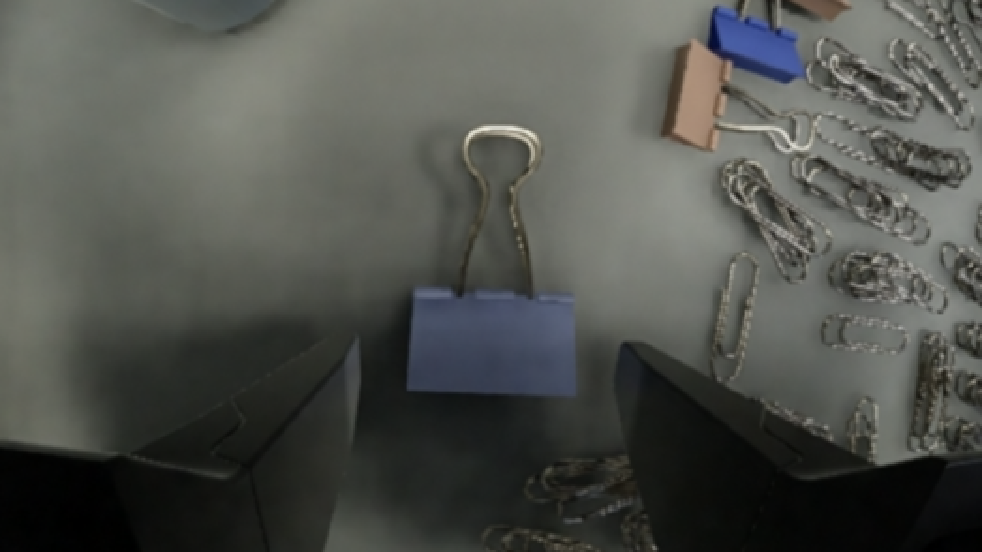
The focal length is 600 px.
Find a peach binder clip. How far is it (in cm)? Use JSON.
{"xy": [684, 117], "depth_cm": 10.4}
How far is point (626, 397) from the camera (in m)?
0.103
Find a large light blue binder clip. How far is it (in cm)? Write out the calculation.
Position in the image: (442, 338)
Edge pixels: (491, 124), (491, 394)
Apparent size = 394 - 124 = 270 px
Physical size ≈ 5.3 cm
Depth = focal length * physical size / apparent size = 600 * 5.3 / 270 = 11.8 cm
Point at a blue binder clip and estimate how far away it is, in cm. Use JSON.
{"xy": [733, 46], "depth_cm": 10.0}
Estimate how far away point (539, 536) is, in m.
0.129
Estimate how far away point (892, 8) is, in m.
0.098
